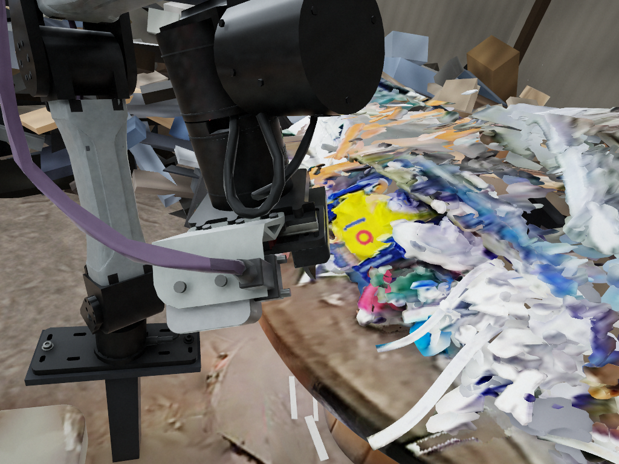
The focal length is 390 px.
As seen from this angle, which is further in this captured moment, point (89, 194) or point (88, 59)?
point (89, 194)

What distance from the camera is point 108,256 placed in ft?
1.382

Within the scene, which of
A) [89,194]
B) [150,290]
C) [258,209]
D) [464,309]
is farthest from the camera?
[150,290]

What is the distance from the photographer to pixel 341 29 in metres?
0.160

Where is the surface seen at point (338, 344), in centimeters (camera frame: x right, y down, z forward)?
(2.9, 11.4, 39.3)

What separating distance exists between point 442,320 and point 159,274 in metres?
0.276

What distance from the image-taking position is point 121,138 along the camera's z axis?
40.7 cm

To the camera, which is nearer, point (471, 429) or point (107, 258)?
point (471, 429)

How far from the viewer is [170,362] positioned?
533 millimetres

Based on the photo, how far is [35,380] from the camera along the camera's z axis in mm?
481

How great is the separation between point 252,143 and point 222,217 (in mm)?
48

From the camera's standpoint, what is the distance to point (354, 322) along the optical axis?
0.423 metres

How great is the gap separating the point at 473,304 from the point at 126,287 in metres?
0.367

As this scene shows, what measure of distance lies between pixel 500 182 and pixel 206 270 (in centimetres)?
91.6

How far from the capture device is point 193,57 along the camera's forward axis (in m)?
0.202

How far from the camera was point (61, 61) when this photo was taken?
0.353 m

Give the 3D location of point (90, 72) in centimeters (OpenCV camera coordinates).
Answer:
(-21.1, -15.3, 37.3)
